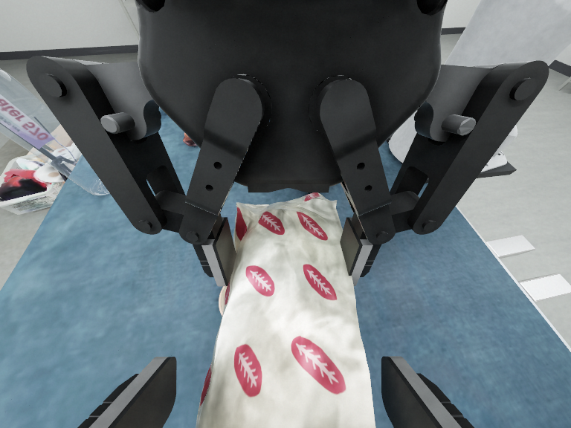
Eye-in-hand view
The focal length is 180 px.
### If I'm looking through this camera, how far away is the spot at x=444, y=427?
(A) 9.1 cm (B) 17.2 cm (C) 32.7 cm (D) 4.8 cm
D

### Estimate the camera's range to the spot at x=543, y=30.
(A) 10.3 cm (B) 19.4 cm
B

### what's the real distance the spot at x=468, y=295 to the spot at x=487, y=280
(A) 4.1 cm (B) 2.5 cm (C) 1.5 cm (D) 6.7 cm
A

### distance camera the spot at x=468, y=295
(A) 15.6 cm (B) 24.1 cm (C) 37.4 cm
B

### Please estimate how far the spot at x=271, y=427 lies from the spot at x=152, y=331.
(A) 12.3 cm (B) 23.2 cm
B

